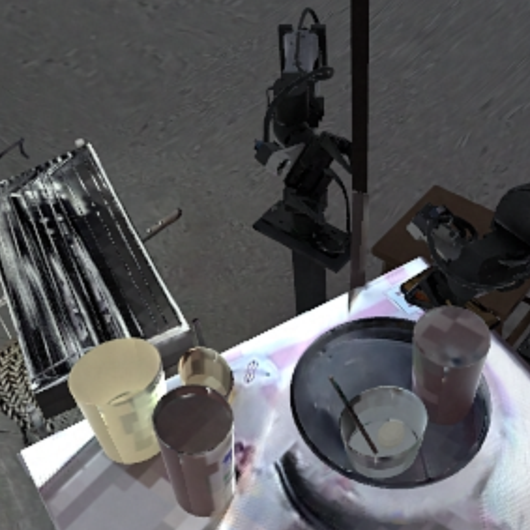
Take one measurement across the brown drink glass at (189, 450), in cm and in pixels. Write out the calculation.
True size ≈ 8.5 cm
Endpoints: (161, 450), (234, 450)
Apparent size = 234 − 161 = 73 px
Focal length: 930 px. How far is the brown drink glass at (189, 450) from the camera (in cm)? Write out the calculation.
Distance from the camera = focal length × true size / apparent size = 930 × 8.5 / 73 = 108.3 cm
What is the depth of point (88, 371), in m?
1.18
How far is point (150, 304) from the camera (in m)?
1.44
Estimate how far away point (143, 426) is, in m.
1.17
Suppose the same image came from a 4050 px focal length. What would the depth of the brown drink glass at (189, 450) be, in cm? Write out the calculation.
Distance from the camera = focal length × true size / apparent size = 4050 × 8.5 / 73 = 471.6 cm
